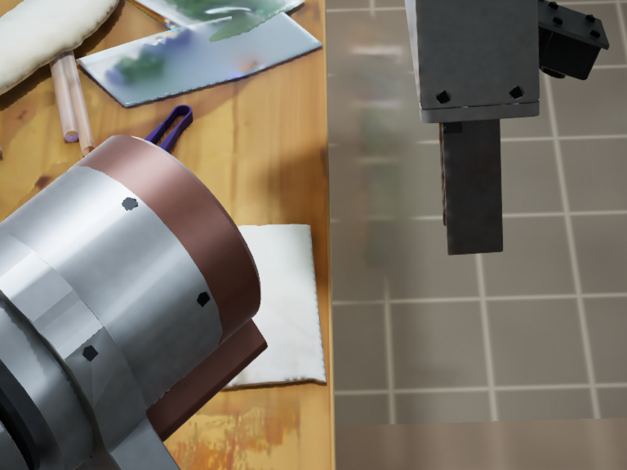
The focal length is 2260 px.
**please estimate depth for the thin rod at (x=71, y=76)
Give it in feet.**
4.8

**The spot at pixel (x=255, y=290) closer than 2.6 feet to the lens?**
Yes

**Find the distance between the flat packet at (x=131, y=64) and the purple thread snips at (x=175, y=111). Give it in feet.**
0.2

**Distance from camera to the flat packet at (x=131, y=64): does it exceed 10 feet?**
No

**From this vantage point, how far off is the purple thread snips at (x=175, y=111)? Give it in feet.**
4.7

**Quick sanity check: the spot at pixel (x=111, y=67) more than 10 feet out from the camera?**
No

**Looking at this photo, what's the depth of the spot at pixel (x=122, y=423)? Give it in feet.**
2.0

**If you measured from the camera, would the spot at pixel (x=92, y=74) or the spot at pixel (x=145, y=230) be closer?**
spot at pixel (x=145, y=230)

